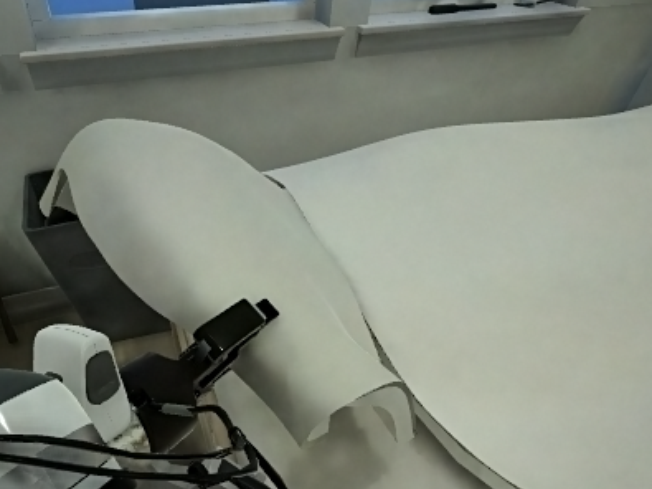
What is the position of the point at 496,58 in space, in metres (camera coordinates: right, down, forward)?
(0.606, -0.682, 1.806)

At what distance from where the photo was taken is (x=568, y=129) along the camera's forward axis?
128.1cm

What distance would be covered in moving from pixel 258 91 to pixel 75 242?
2.384 feet

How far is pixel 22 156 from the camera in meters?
1.181

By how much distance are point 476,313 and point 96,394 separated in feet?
2.071

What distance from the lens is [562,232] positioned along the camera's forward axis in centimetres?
93.6

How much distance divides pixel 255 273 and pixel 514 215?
0.666 meters

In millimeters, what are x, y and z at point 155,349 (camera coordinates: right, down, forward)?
(-604, 371, 1504)

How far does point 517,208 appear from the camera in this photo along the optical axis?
3.213 feet

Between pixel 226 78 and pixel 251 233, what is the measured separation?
975 millimetres

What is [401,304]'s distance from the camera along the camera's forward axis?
0.755m

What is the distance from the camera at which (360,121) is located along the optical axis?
1684 mm

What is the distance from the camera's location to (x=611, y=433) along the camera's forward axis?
0.684 meters

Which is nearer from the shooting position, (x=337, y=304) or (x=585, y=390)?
(x=337, y=304)

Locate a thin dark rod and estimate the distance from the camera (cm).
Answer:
(0, 308), 136.2 cm

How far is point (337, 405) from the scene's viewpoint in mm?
394

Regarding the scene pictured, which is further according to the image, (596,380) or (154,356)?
(596,380)

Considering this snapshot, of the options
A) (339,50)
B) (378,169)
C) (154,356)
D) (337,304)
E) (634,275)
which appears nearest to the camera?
(154,356)
